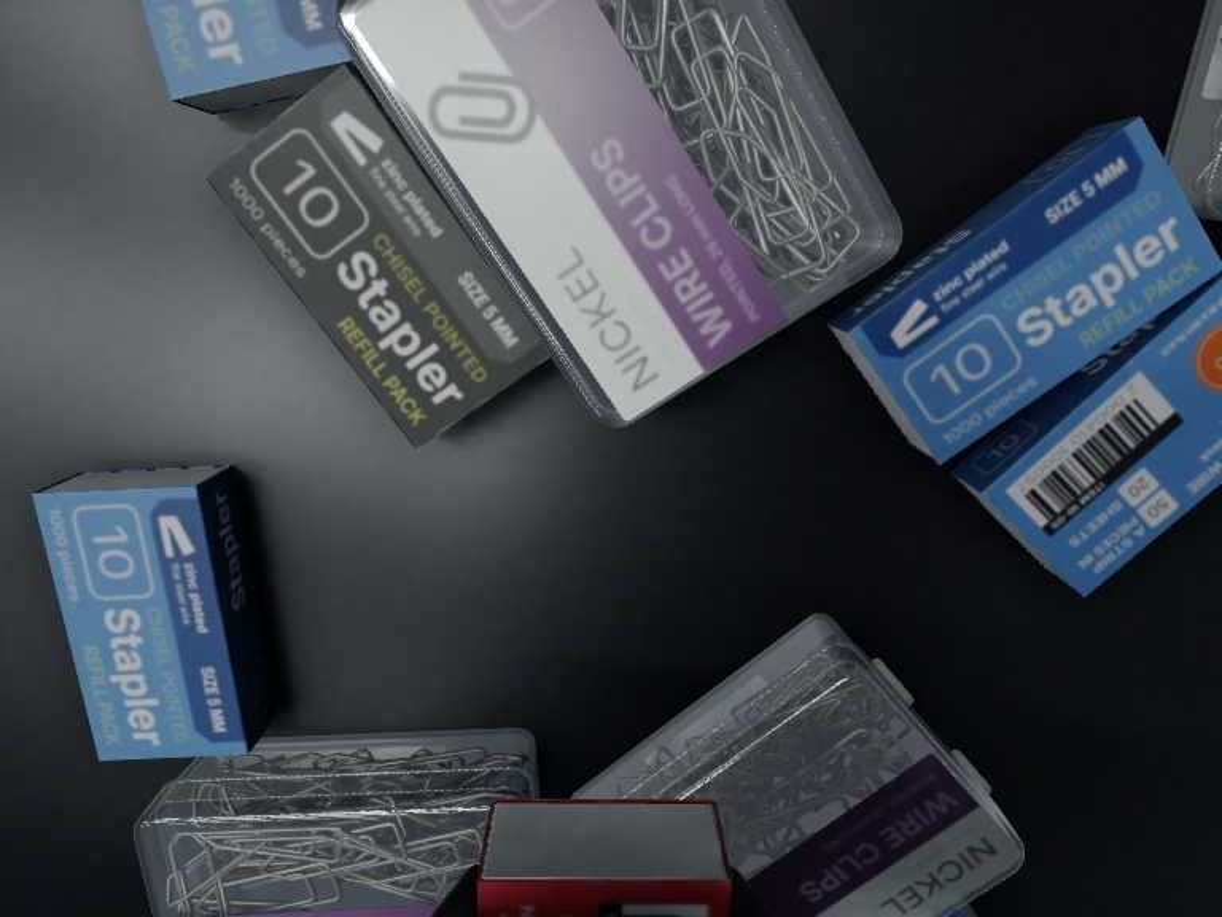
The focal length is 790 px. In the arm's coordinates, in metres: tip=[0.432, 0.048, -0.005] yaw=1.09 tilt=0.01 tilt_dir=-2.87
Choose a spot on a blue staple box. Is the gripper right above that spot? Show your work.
Blue staple box: at (145, 575)
Where the gripper would land: (605, 681)
Error right in the picture ≈ -0.077 m
Error up in the picture ≈ 0.027 m
Picture right, in the arm's axes = (cos(yaw), sin(yaw)) = (cos(1.09), sin(1.09)) = (0.462, 0.887)
Picture up, in the arm's axes = (-sin(yaw), cos(yaw)) = (-0.887, 0.462)
Move = error right × picture right + error up × picture up = -0.077 × (0.462, 0.887) + 0.027 × (-0.887, 0.462) = (-0.060, -0.056) m
New position = tip + move = (0.432, 0.048) + (-0.060, -0.056) = (0.372, -0.008) m
Length of the move = √((-0.060)² + (-0.056)²) = 0.082 m
Lined up (within 0.02 m)? 0.082 ≥ 0.02, so no
